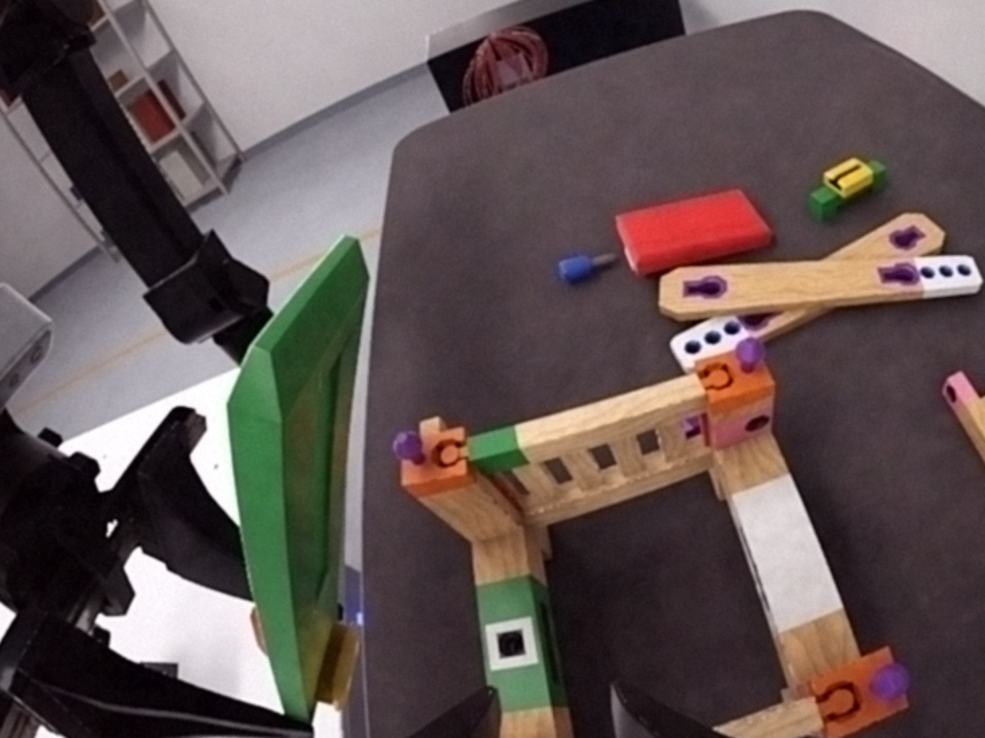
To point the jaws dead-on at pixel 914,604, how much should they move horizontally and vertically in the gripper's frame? right by 19.7 centimetres, then down by 7.3 centimetres
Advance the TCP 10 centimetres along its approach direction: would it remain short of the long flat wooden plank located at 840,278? yes
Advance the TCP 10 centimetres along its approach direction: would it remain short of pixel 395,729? yes
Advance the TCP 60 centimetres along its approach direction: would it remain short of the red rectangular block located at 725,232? no
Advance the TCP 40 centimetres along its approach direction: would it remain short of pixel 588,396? no
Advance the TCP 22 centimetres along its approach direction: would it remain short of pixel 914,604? no
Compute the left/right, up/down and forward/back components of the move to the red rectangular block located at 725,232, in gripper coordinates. right by 14.1 centimetres, then up by 15.2 centimetres, then forward by 31.3 centimetres
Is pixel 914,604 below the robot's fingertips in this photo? no
